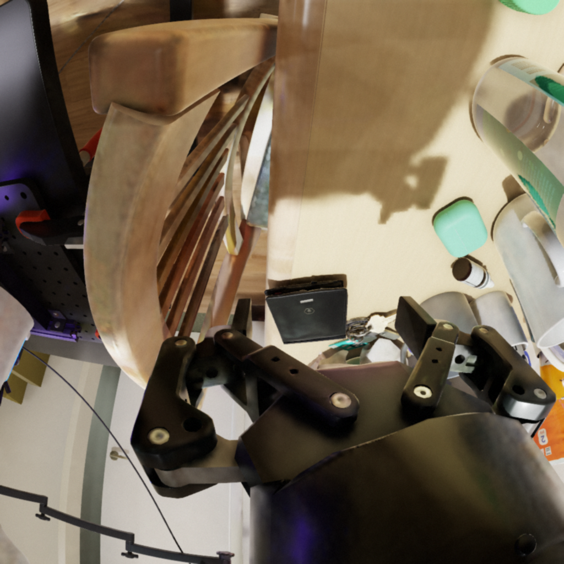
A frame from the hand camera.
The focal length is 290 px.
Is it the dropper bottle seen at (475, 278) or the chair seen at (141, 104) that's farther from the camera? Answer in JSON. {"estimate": "dropper bottle"}
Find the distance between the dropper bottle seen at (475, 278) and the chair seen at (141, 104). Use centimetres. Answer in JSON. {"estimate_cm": 31.6}
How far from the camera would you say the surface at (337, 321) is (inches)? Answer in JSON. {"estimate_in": 12.9}
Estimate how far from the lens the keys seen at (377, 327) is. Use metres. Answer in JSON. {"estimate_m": 0.359}
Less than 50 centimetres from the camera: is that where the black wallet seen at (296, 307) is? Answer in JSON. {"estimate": true}
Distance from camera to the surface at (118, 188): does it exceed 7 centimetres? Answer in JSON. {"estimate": true}
